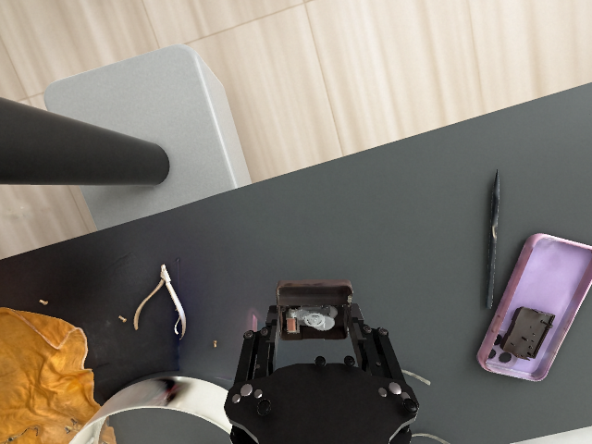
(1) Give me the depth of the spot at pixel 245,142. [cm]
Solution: about 89.3 cm
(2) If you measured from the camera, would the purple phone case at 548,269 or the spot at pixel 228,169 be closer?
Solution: the purple phone case at 548,269
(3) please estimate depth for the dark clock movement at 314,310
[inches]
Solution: about 6.2 in
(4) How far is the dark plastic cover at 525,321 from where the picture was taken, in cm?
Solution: about 22.8 cm
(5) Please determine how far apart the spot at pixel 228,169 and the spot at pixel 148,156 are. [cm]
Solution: about 19.8 cm
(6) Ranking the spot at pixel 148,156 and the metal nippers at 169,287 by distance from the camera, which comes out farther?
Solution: the spot at pixel 148,156
